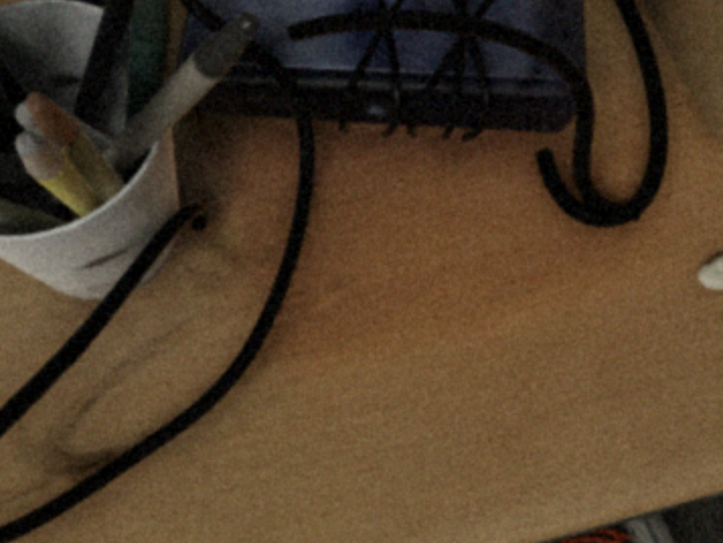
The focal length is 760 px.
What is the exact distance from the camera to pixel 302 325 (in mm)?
263

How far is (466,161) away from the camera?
288 millimetres

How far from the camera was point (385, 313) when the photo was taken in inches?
10.50

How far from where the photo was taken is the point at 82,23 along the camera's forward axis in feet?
0.67

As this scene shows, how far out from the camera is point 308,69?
0.853ft

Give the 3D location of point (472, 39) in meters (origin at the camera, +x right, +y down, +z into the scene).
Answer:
(0.036, -0.079, 0.261)

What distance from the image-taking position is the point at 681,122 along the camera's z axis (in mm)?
299

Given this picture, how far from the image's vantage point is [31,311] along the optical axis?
0.26m

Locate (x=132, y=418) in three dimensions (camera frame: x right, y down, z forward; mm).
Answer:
(-77, 49, 248)

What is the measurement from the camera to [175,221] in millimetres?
232

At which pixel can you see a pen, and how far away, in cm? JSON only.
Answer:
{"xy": [146, 82], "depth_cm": 16.5}

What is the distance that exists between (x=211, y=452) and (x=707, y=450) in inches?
6.05
